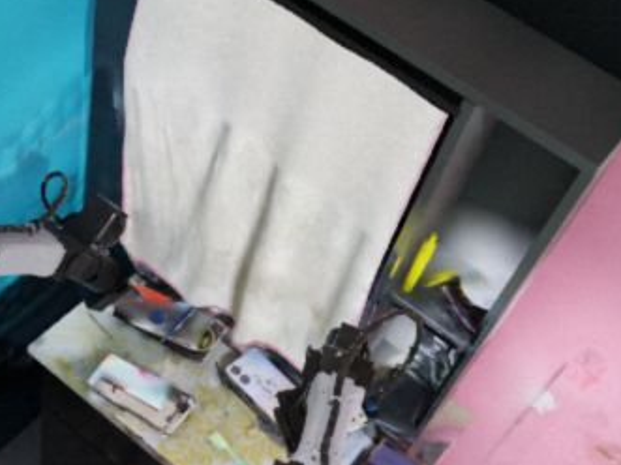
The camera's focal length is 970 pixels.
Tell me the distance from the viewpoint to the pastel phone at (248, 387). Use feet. 5.1ft
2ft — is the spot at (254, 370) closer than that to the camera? no
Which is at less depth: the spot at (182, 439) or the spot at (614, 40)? the spot at (614, 40)
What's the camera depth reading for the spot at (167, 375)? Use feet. 5.1ft
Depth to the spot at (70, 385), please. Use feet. 5.0ft
